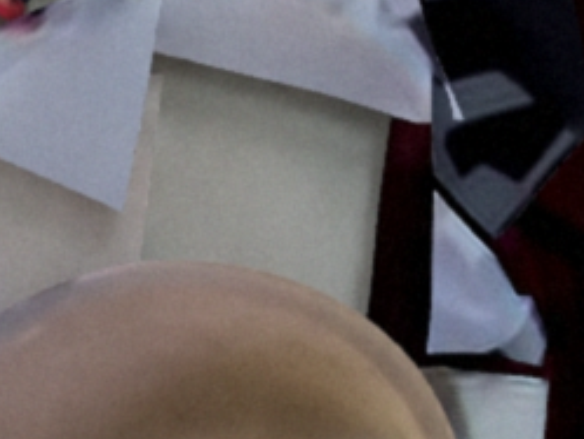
### depth from camera for the white paper seen at (85, 69)
Reply in plain English.
The white paper seen at (85, 69) has a depth from the camera of 44 cm.

### What's the 3D distance the pale white scrap seen at (510, 332) to point (139, 57)? Reply in plain English.
Measured in 3D, the distance from the pale white scrap seen at (510, 332) to point (139, 57) is 21 cm.

### the depth at the bent red pipe cleaner seen at (3, 8)? Reply in plain English.
In this image, the depth of the bent red pipe cleaner seen at (3, 8) is roughly 47 cm.

### Quick one: depth of the pale white scrap seen at (510, 332)? Reply in plain English.
Seen from the camera, the pale white scrap seen at (510, 332) lies at a depth of 33 cm.

### How long would a straight line from the bent red pipe cleaner seen at (3, 8) to point (474, 381) be? Reply in plain English.
A string stretched from the bent red pipe cleaner seen at (3, 8) to point (474, 381) would measure 29 cm.

